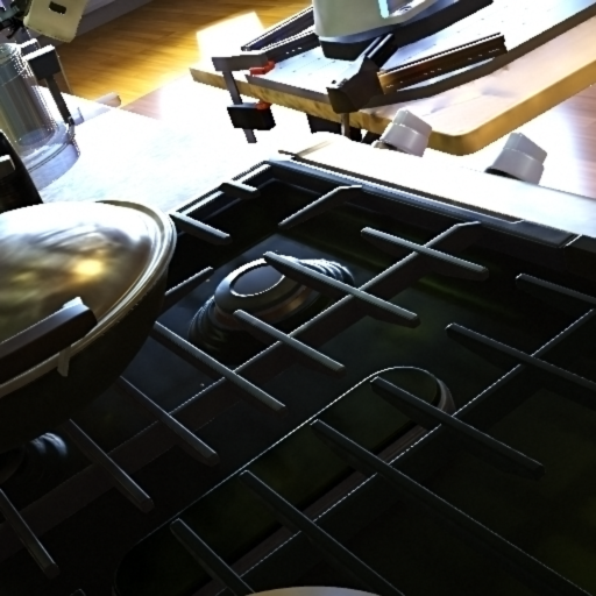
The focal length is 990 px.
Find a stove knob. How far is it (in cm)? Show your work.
Pixel: (530, 154)
Edges: (499, 147), (542, 164)
Size in pixels = √((542 − 499)² + (164 − 147)²) = 46 px
True size ≈ 3.6 cm
Distance from the camera = focal length × true size / size in pixels = 990 × 3.6 / 46 = 77.5 cm
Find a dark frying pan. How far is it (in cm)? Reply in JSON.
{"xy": [61, 384], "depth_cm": 56.2}
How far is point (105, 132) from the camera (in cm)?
123.6
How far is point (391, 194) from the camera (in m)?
0.772
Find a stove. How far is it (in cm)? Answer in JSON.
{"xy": [26, 525], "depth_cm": 54.0}
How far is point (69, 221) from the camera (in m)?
0.646
